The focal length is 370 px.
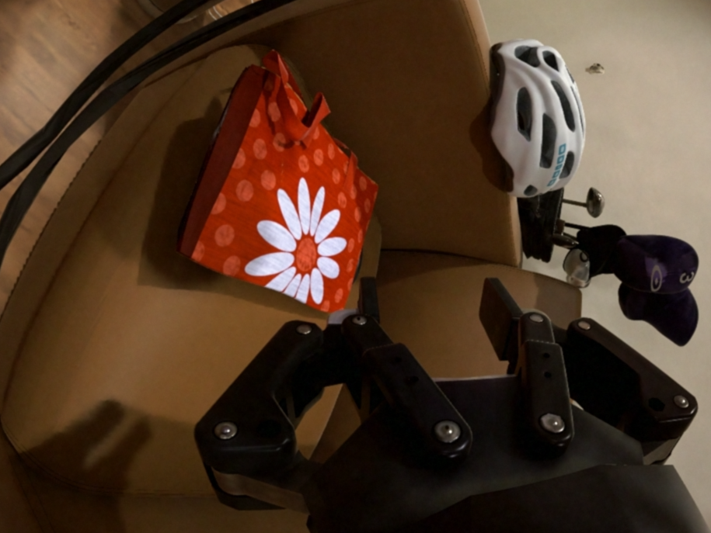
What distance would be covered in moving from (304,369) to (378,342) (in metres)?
0.03

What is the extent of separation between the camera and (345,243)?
0.48 meters

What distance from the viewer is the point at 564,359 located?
11.7 cm

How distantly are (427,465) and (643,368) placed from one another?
0.08m

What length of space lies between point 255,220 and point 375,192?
0.26 meters

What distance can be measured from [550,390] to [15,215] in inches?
5.48

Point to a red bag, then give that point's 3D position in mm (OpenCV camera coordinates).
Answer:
(308,209), at (-51, -63, 401)

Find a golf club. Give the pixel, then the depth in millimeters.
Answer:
(660,269), 482 millimeters

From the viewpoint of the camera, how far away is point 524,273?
0.69 metres

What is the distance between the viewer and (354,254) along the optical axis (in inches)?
20.28

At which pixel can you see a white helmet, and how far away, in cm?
[526, 105], 37.1 cm

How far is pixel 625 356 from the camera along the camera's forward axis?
97 millimetres

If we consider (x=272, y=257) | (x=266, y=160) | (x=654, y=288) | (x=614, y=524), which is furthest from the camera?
(x=654, y=288)

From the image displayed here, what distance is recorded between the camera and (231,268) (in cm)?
32.5

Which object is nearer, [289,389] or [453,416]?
[453,416]

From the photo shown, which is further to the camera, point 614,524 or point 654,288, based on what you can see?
point 654,288

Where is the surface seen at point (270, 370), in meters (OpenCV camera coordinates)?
(-0.023, 0.028, 0.096)

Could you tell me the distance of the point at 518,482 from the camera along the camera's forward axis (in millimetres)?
63

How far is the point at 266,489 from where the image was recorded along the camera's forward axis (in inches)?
2.84

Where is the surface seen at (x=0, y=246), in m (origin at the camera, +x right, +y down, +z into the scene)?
(-0.082, -0.005, 0.058)
